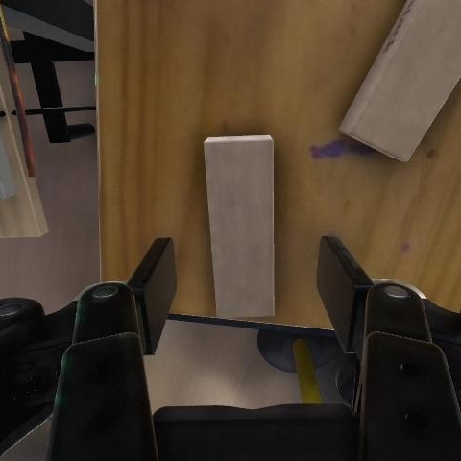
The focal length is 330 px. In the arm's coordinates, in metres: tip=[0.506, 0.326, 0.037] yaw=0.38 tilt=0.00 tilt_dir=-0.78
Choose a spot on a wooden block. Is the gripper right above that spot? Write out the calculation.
Wooden block: pixel (235, 157)
Going straight down, the gripper lands at: (247, 247)
Gap right in the picture ~ -0.005 m
Gap up in the picture ~ 0.036 m
Picture right, in the arm's axes = (cos(yaw), sin(yaw)) = (cos(0.38), sin(0.38)) = (0.929, 0.371)
Picture up, in the arm's axes = (-sin(yaw), cos(yaw)) = (-0.371, 0.929)
Move = gap right * picture right + gap up * picture up = -0.005 * (0.929, 0.371) + 0.036 * (-0.371, 0.929) = (-0.018, 0.032) m
Target = tip + move = (0.506, 0.326) + (-0.018, 0.032) = (0.488, 0.358) m
Length of the move = sqrt((-0.018)**2 + 0.032**2) = 0.037 m
Lined up (within 0.02 m)? 0.037 >= 0.02, so no
